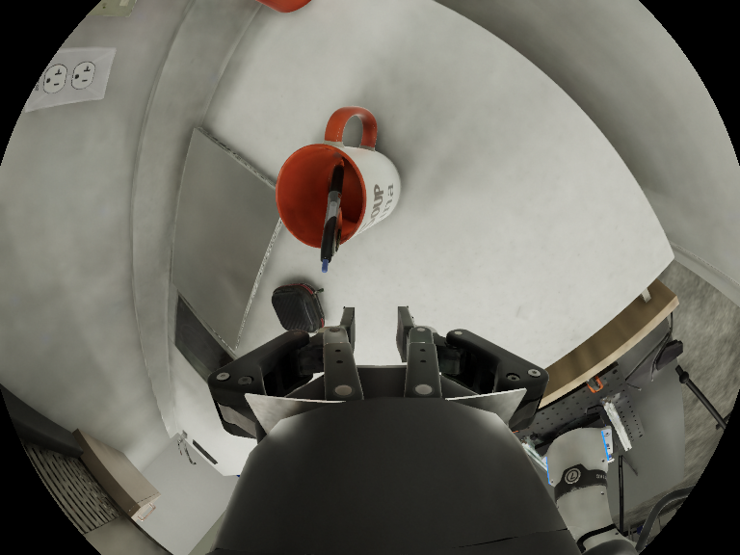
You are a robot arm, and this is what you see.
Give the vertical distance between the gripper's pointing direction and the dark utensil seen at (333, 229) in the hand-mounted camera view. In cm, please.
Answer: The gripper's vertical error to the dark utensil seen at (333, 229), expressed in its own frame, is 6.1 cm up.
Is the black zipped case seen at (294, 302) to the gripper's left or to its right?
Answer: Aligning the TCP with the black zipped case requires a shift to the left.
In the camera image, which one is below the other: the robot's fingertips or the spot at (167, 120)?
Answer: In the camera image, the robot's fingertips are below the spot at (167, 120).
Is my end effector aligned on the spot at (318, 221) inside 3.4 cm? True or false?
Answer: False
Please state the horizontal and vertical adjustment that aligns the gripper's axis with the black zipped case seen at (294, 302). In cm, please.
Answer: The sideways and vertical offset from the gripper's axis to the black zipped case seen at (294, 302) is 10.2 cm left and 3.6 cm down.
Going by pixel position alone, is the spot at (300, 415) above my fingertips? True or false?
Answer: False.
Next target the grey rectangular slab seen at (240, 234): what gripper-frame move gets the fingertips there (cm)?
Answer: Expressed in the hand's own frame, the displacement to the grey rectangular slab is 18.8 cm left, 5.3 cm up and 18.1 cm forward.
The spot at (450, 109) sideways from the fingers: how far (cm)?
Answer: Taken left-right from the claw, the spot at (450, 109) is located 7.3 cm right.
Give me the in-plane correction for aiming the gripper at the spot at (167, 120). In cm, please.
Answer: To line the gripper up with the spot at (167, 120), it should move 30.5 cm left and 23.8 cm up.
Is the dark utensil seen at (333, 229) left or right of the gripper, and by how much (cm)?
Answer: Seen from the wrist camera, the dark utensil seen at (333, 229) is offset from the fingertips by 3.2 cm left.
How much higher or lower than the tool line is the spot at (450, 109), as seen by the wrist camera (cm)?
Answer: According to the wrist camera, the spot at (450, 109) sits relative to the claw's center line at 18.0 cm up.
